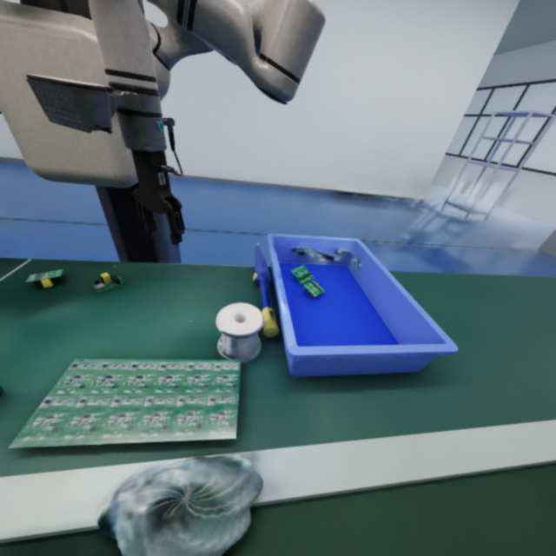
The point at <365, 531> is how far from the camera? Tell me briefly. It's roughly 8.8 inches from the lens.
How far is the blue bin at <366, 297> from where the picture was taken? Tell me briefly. That's 20.3 inches.
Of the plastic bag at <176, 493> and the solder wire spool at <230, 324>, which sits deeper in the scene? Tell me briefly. The solder wire spool is deeper.
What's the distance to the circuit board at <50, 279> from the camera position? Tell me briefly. I'd estimate 16.6 inches.
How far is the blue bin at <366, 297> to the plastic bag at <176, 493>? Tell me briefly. About 17.9 inches apart.
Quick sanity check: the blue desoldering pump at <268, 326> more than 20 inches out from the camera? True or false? false
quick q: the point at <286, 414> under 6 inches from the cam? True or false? false
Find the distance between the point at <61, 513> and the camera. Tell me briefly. Its depth is about 7.9 inches.
